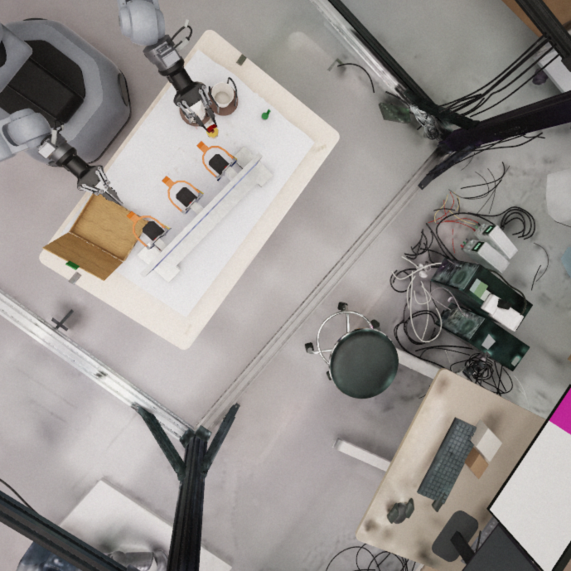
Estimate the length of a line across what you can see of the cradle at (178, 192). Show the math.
True size: about 7.9 cm
Edges: (170, 201), (188, 182)
Size in pixels = sqrt((188 - 170)^2 + (201 - 182)^2) = 26 px
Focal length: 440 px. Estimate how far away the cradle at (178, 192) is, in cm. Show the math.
Distance = focal length * true size / size in pixels = 440 * 7.9 / 26 = 133.7 cm
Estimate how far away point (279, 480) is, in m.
2.394
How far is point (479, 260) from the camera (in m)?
2.428
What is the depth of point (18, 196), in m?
2.005
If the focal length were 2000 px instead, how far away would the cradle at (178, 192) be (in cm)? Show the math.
Distance = focal length * true size / size in pixels = 2000 * 7.9 / 26 = 607.7 cm
